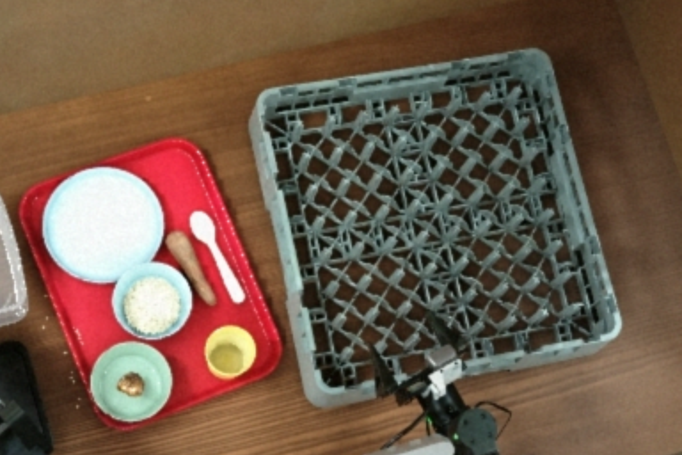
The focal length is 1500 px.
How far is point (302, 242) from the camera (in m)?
2.398
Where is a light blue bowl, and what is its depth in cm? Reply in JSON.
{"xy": [157, 269], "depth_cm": 230.8}
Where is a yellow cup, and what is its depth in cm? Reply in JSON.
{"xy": [233, 352], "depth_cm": 231.8}
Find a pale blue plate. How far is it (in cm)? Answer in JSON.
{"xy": [86, 242], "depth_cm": 233.0}
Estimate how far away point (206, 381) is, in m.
2.303
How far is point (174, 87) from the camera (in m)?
2.439
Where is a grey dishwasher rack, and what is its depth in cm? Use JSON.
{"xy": [569, 208], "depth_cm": 243.5}
